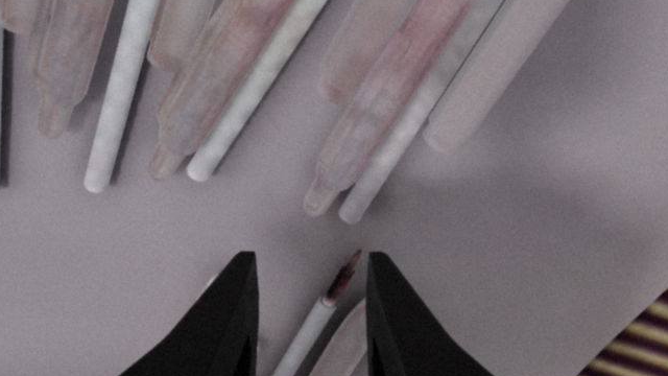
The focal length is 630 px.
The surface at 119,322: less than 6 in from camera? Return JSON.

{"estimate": false}

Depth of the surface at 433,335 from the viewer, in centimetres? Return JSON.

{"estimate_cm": 8.1}

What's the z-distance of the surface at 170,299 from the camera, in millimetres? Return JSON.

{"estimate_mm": 191}

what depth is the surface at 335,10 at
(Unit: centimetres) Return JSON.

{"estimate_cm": 13.9}

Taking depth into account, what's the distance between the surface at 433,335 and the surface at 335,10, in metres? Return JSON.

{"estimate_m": 0.083}

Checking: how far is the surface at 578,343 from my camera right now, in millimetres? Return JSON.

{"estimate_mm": 204}

